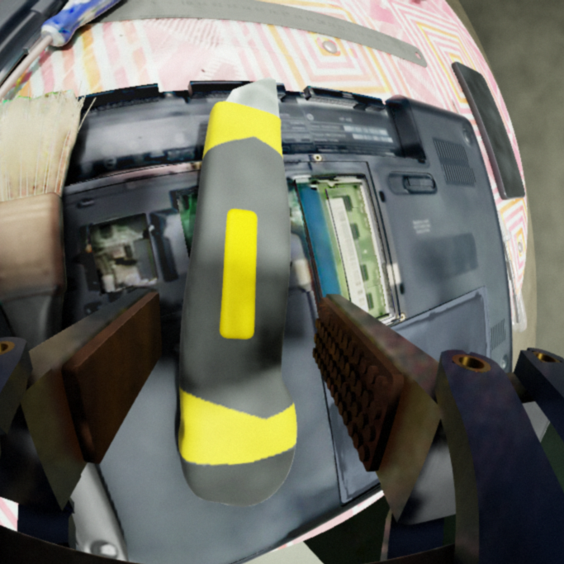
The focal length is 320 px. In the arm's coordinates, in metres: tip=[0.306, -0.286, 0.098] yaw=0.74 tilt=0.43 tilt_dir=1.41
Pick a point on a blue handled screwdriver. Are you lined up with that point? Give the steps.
Blue handled screwdriver: pixel (56, 36)
Where the gripper would land: (222, 321)
Gap right in the image ≈ -0.088 m
Gap up in the image ≈ 0.136 m
Image right, in the arm's axes = (cos(yaw), sin(yaw)) = (cos(0.74), sin(0.74)) = (0.738, 0.674)
Image up, in the arm's axes = (-sin(yaw), cos(yaw)) = (-0.674, 0.738)
Move = gap right × image right + gap up × image up = -0.088 × (0.738, 0.674) + 0.136 × (-0.674, 0.738) = (-0.157, 0.041) m
Target = tip + move = (0.306, -0.286) + (-0.157, 0.041) = (0.149, -0.245) m
Length of the move = √((-0.157)² + 0.041²) = 0.162 m
Lined up (within 0.02 m)? 0.162 ≥ 0.02, so no
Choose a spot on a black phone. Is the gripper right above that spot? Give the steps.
Black phone: pixel (502, 143)
Where the gripper would land: (222, 321)
Gap right in the image ≈ 0.310 m
Gap up in the image ≈ 0.195 m
Image right, in the arm's axes = (cos(yaw), sin(yaw)) = (cos(0.74), sin(0.74)) = (0.738, 0.674)
Image up, in the arm's axes = (-sin(yaw), cos(yaw)) = (-0.674, 0.738)
Move = gap right × image right + gap up × image up = 0.310 × (0.738, 0.674) + 0.195 × (-0.674, 0.738) = (0.097, 0.353) m
Target = tip + move = (0.306, -0.286) + (0.097, 0.353) = (0.403, 0.067) m
Length of the move = √(0.097² + 0.353²) = 0.366 m
Lined up (within 0.02 m)? 0.366 ≥ 0.02, so no
